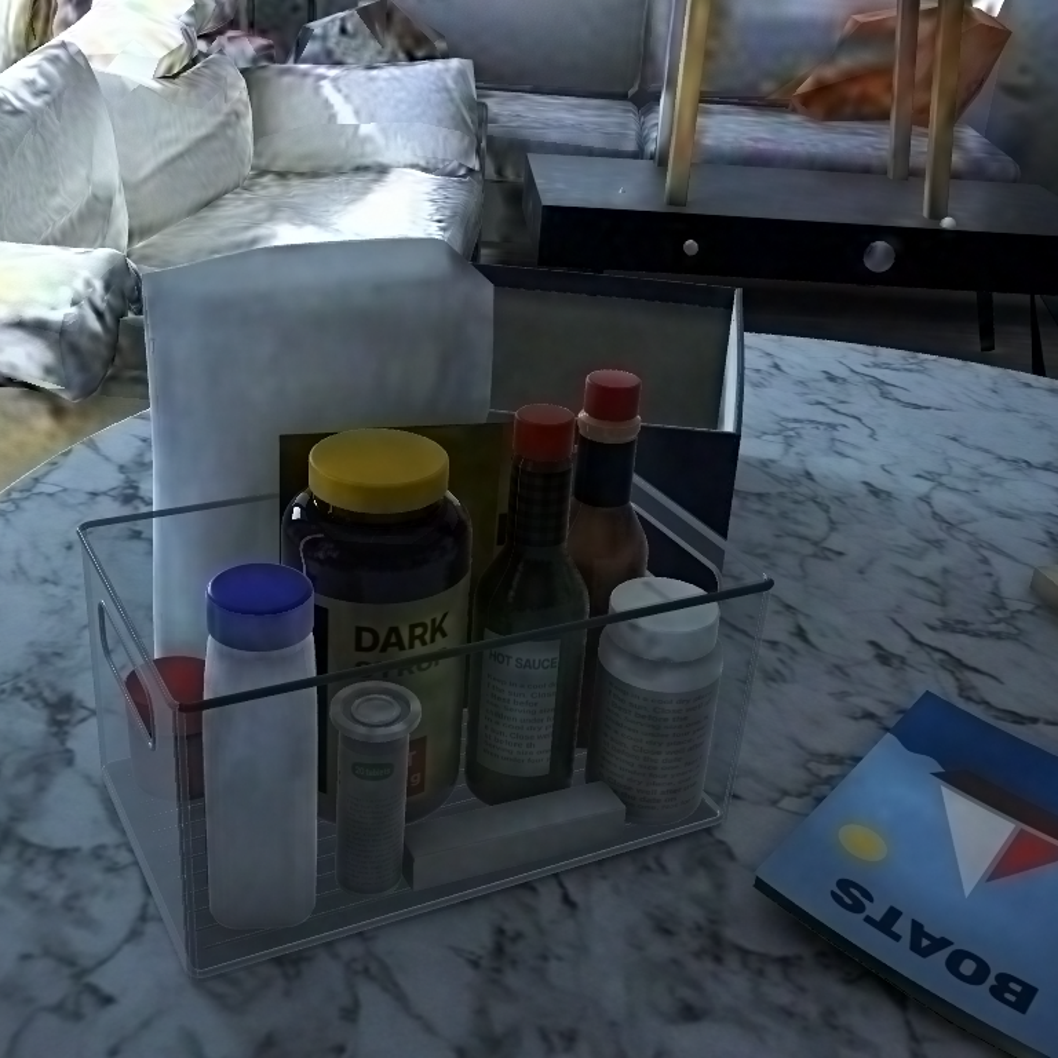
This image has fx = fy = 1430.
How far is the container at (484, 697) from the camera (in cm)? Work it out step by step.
Actual span ≈ 27.4 cm
Edges: (100, 758), (759, 654)
Span in the image = √((759 - 100)² + (758 - 654)²) = 667 px
Depth = focal length · actual span / span in the image = 1430 · 27.4 / 667 = 58.7 cm
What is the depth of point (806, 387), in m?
1.143
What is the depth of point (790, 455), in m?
1.017
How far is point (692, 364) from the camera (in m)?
0.999
